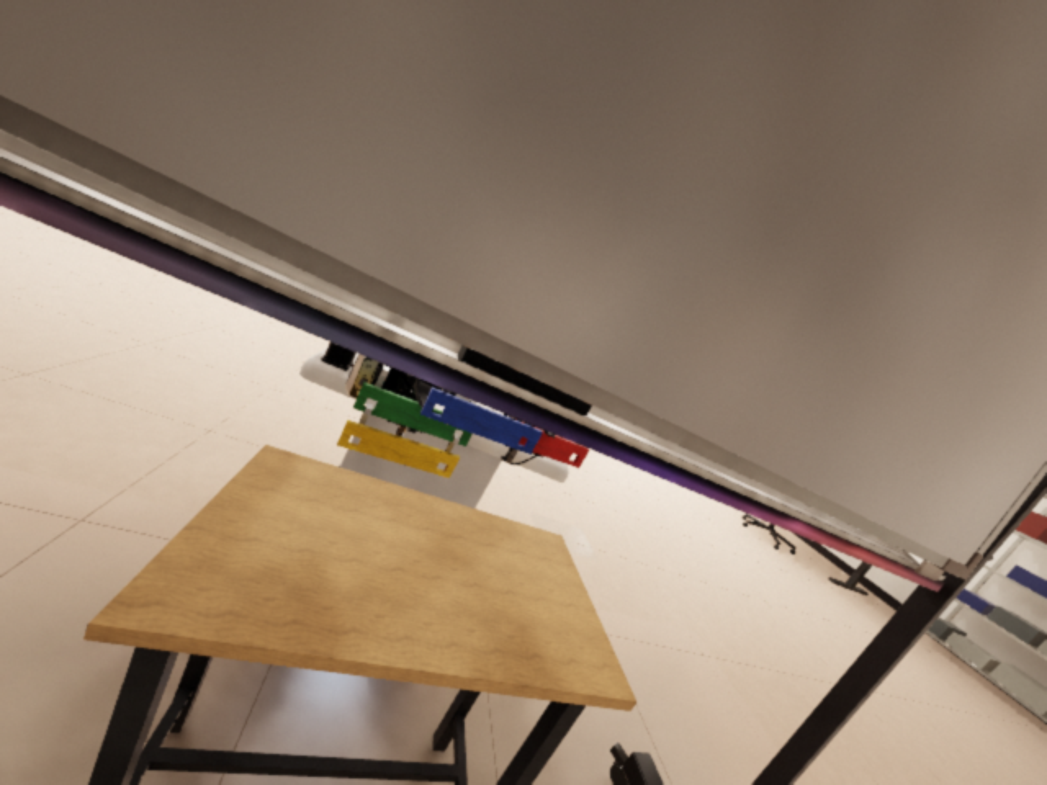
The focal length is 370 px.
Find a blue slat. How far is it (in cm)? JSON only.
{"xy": [488, 427], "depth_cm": 48.0}
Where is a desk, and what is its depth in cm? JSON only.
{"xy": [409, 601], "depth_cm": 50.6}
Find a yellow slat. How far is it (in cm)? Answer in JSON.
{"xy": [413, 452], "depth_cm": 51.2}
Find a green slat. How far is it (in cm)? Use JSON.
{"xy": [409, 409], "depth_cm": 49.1}
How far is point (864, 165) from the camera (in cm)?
37.7
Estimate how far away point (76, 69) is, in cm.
23.5
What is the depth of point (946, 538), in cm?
58.8
